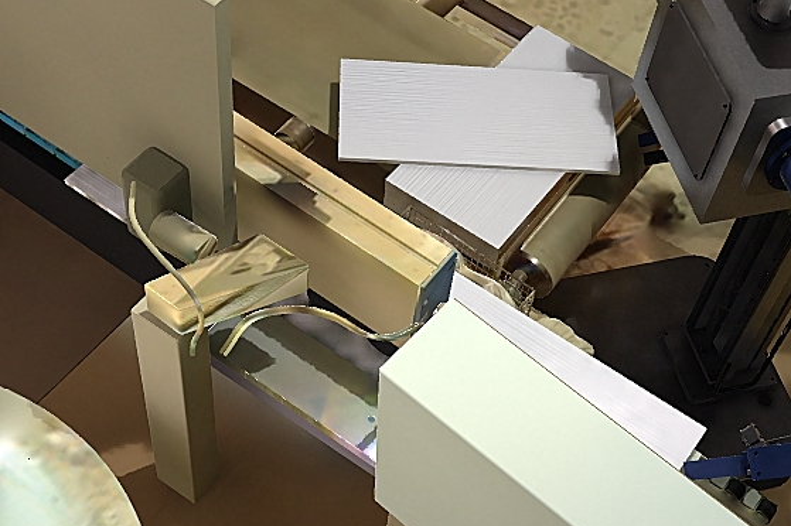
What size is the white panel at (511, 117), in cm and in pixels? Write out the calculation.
True size ~ 49.9 cm
Edges: (339, 109), (613, 123)
Apparent size = sqrt((613 - 339)**2 + (123 - 109)**2) = 274 px
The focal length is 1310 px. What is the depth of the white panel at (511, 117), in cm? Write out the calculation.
Depth = focal length * true size / apparent size = 1310 * 49.9 / 274 = 238.6 cm
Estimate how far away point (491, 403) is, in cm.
123.5
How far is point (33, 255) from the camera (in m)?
2.313
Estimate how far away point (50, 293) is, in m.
2.273
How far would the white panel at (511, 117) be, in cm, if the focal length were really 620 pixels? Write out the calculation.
Depth = focal length * true size / apparent size = 620 * 49.9 / 274 = 112.9 cm
